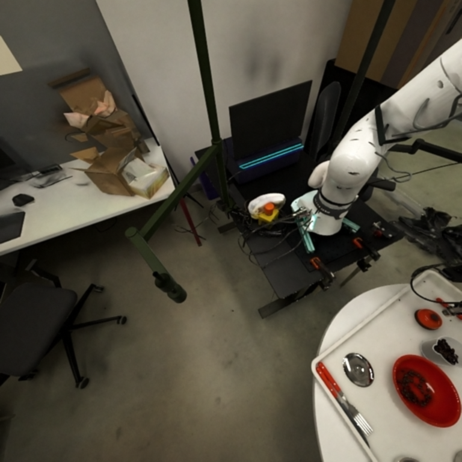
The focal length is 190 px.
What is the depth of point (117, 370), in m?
1.300
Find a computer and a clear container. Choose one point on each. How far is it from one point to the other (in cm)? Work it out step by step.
Computer: pixel (264, 118), depth: about 83.1 cm
Clear container: pixel (427, 347), depth: about 61.2 cm
Difference across the image: about 100.7 cm
Depth difference = 83.1 - 61.2 = 21.9 cm
Distance = sqrt(difference across the image^2 + depth difference^2) = sqrt(100.7^2 + 21.9^2) = 103.1 cm
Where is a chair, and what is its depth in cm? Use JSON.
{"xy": [50, 308], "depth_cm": 111.8}
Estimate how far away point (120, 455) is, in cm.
107.1
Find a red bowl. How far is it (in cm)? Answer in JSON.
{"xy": [444, 416], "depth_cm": 52.4}
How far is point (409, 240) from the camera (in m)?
1.620
